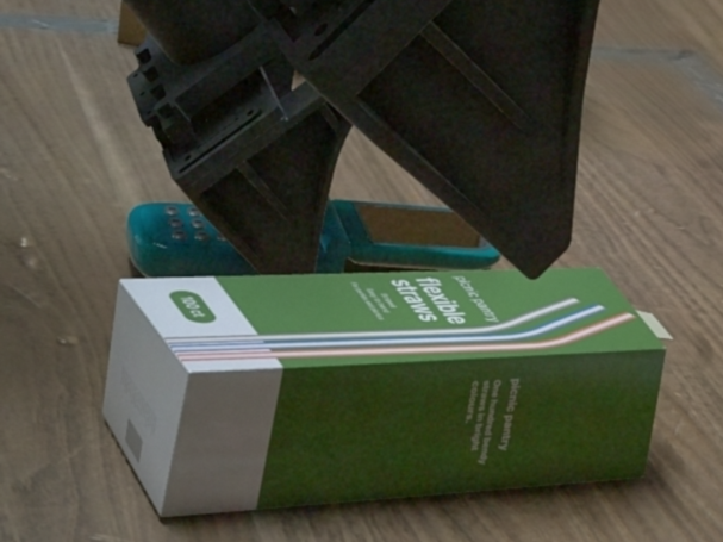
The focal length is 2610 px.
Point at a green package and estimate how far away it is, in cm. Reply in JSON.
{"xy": [452, 421], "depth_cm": 93.3}
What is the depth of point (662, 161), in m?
1.300
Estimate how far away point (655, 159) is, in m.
1.302
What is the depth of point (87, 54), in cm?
130.0
